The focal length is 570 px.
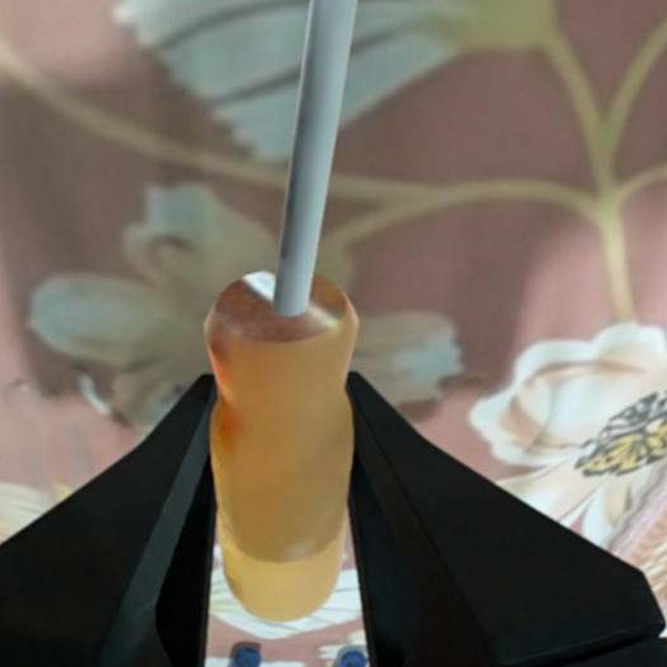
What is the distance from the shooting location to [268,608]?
4.85 inches

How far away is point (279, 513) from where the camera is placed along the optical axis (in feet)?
0.33

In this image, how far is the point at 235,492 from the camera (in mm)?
100

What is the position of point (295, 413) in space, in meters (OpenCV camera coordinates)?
(-0.006, 0.013, 0.089)

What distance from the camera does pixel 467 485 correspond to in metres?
0.07

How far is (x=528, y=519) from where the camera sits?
0.06m

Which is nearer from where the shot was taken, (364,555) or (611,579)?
(611,579)

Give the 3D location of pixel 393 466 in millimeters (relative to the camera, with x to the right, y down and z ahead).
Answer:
(8, 18, 76)

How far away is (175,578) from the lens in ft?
0.31

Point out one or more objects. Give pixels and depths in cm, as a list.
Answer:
- orange screwdriver [282,420]: 8.9 cm

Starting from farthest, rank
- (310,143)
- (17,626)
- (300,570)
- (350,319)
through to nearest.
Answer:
(300,570) → (350,319) → (310,143) → (17,626)

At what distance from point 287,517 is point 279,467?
0.045ft

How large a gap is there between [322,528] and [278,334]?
0.152 feet

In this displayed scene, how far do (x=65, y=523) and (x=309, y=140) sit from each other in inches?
2.13

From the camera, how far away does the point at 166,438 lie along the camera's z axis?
0.271 feet

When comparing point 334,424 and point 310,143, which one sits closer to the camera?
point 310,143

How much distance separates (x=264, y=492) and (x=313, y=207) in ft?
0.17

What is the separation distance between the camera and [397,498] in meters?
0.07
